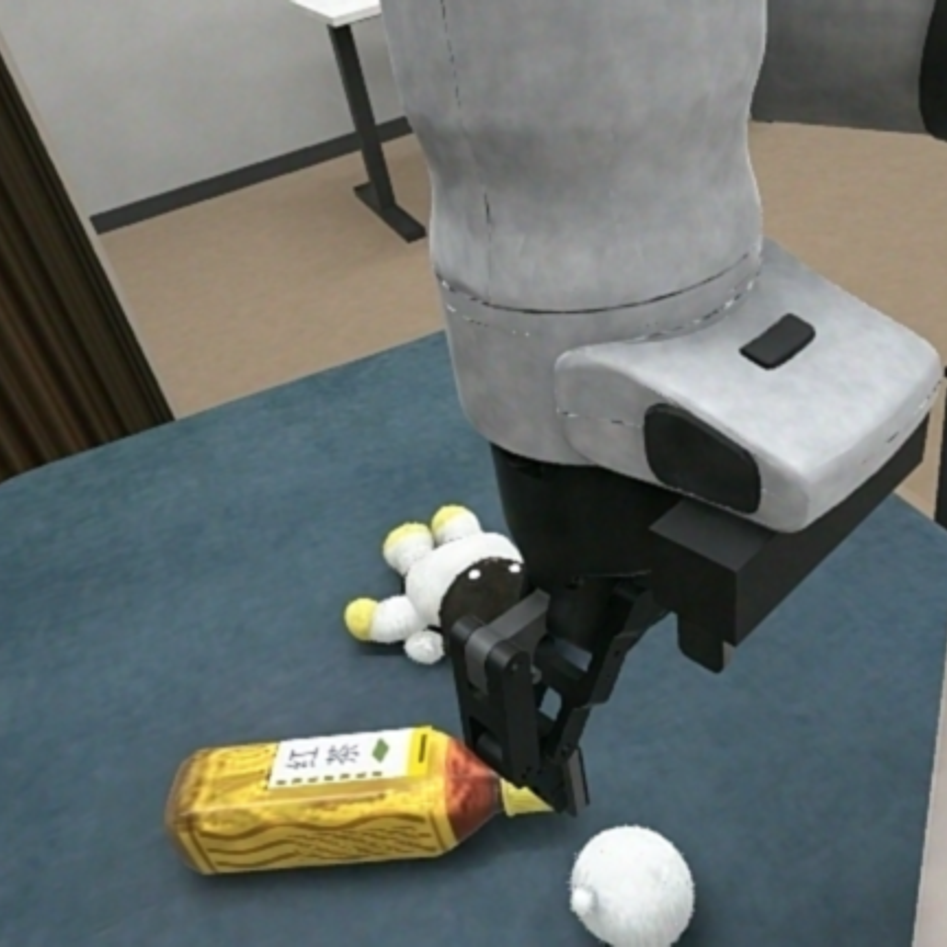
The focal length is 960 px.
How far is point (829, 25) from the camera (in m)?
0.231
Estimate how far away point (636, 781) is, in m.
0.553
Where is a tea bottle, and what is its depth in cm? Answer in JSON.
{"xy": [229, 829], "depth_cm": 52.2}
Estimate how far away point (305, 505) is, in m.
0.840
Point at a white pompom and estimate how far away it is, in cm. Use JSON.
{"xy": [636, 862], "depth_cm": 45.7}
